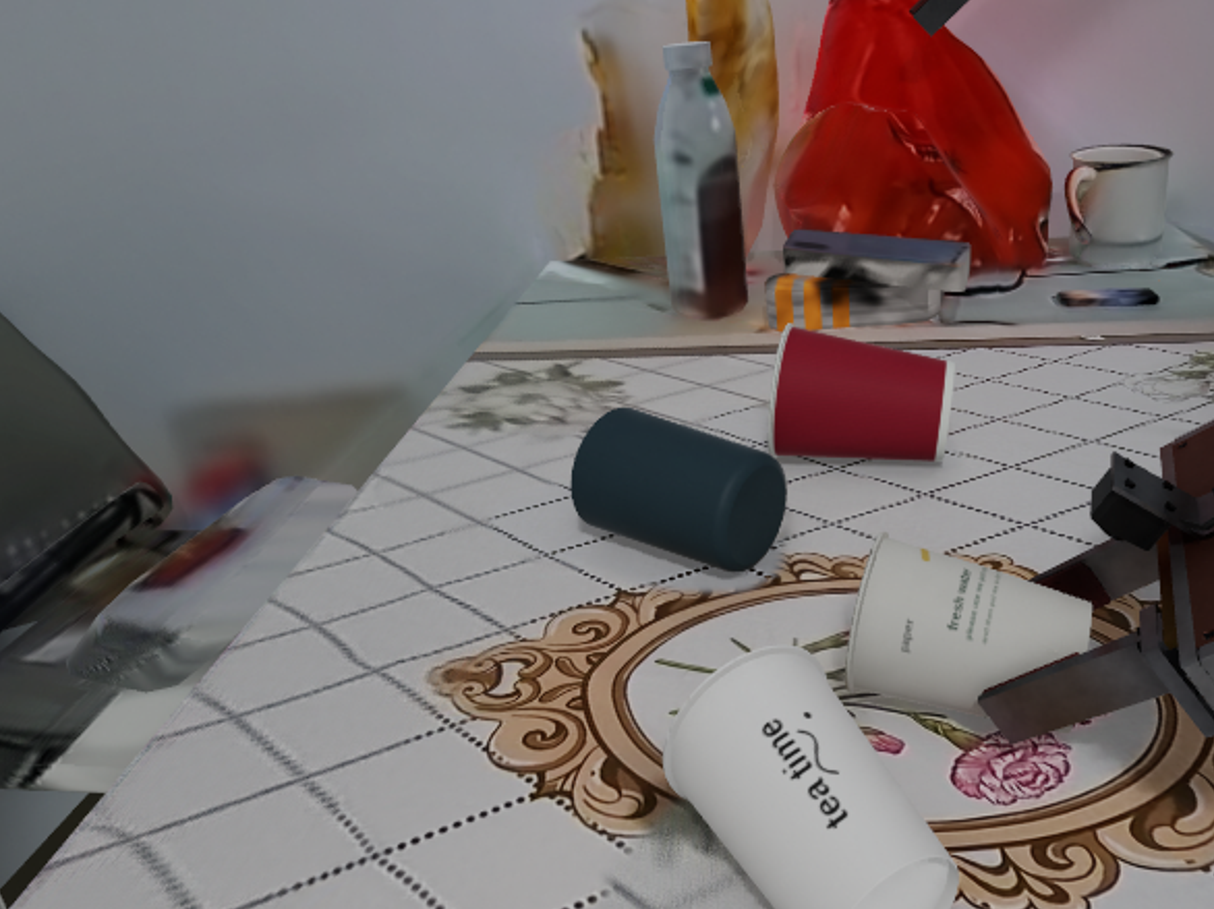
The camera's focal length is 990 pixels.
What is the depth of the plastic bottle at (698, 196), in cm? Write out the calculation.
True span ≈ 22.2 cm
Edge pixels: (689, 68), (708, 318)
Span in pixels = √((708 - 689)² + (318 - 68)²) = 251 px
Distance = focal length × true span / span in pixels = 990 × 22.2 / 251 = 87.6 cm
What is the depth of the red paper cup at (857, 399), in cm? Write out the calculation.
True span ≈ 10.7 cm
Edge pixels: (771, 388), (950, 411)
Span in pixels = √((950 - 771)² + (411 - 388)²) = 180 px
Distance = focal length × true span / span in pixels = 990 × 10.7 / 180 = 58.9 cm
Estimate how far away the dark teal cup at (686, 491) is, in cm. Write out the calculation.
True span ≈ 11.8 cm
Edge pixels: (576, 455), (780, 523)
Span in pixels = √((780 - 576)² + (523 - 455)²) = 215 px
Distance = focal length × true span / span in pixels = 990 × 11.8 / 215 = 54.3 cm
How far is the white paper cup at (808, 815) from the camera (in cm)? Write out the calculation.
True span ≈ 5.8 cm
Edge pixels: (738, 863), (884, 764)
Span in pixels = √((884 - 738)² + (863 - 764)²) = 176 px
Distance = focal length × true span / span in pixels = 990 × 5.8 / 176 = 32.6 cm
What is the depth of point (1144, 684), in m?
0.35
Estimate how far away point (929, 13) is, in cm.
77.9
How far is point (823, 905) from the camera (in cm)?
29.1
